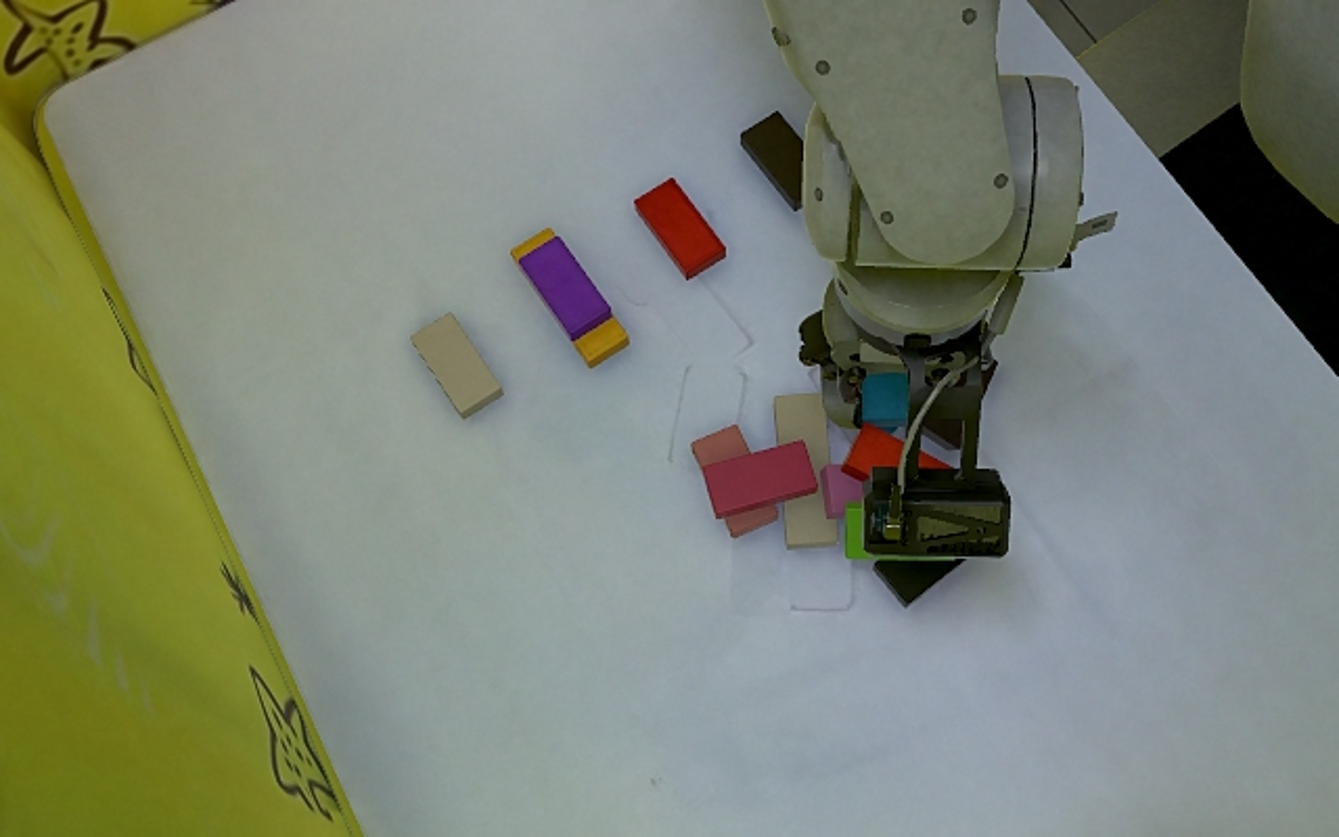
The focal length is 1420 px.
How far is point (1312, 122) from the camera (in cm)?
79.0
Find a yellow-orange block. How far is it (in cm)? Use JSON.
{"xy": [605, 333], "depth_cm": 84.5}
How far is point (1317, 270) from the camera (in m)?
1.288
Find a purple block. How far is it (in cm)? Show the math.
Pixel: (542, 262)
Edge pixels: (536, 247), (594, 329)
Apparent size = sqrt((594 - 536)^2 + (329 - 247)^2) = 100 px
True size ≈ 6.2 cm
Distance from the camera = focal length * true size / apparent size = 1420 * 6.2 / 100 = 88.0 cm
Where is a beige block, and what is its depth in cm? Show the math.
Pixel: (459, 365)
Edge pixels: (429, 324), (484, 407)
Apparent size = sqrt((484 - 429)^2 + (407 - 324)^2) = 100 px
True size ≈ 6.2 cm
Distance from the camera = focal length * true size / apparent size = 1420 * 6.2 / 100 = 88.0 cm
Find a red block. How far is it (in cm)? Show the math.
Pixel: (683, 220)
Edge pixels: (651, 190), (709, 267)
Apparent size = sqrt((709 - 651)^2 + (267 - 190)^2) = 96 px
True size ≈ 6.1 cm
Distance from the camera = focal length * true size / apparent size = 1420 * 6.1 / 96 = 90.2 cm
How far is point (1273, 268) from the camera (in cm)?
131.4
